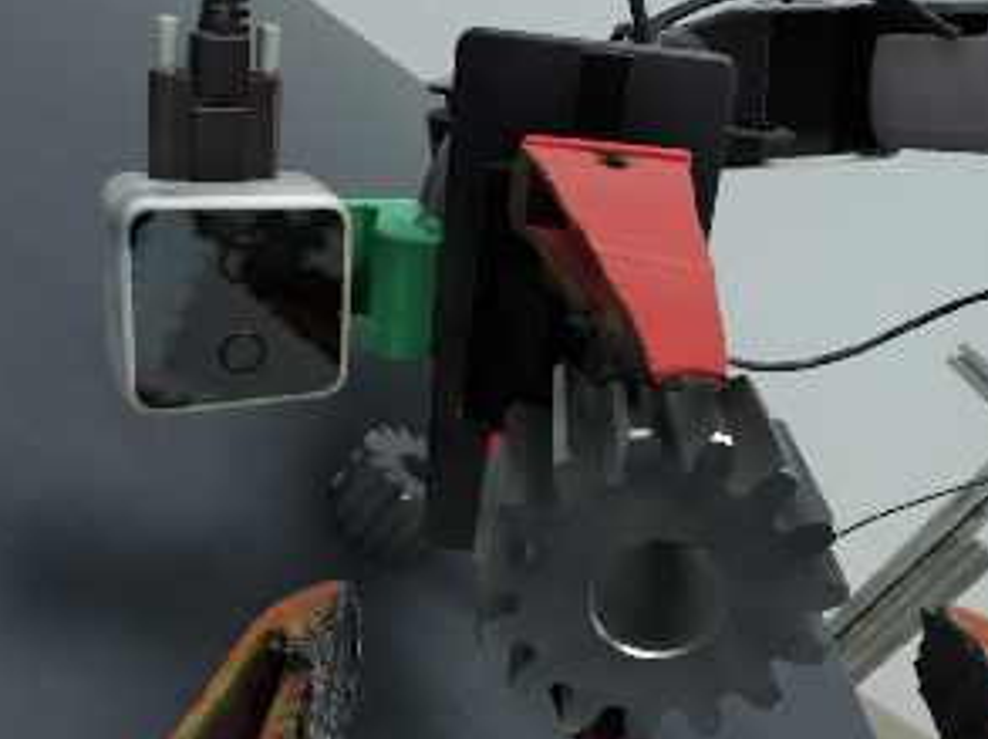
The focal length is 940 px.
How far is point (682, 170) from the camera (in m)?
0.152
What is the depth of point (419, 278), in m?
0.187
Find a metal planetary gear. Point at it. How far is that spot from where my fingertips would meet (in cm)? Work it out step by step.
Where the fingertips would meet: pixel (642, 645), depth ≈ 10.2 cm
Metal planetary gear: pixel (659, 507), depth ≈ 10.0 cm
Ahead = object depth - fingertip depth = 10.0 - 10.2 = -0.2 cm
Right of the fingertips ≈ 0.2 cm
Down from the fingertips ≈ -1.5 cm
Straight-line distance = √(ahead² + right² + down²) = √((-0.2)² + 0.2² + (-1.5)²) = 1.5 cm
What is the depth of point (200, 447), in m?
0.299
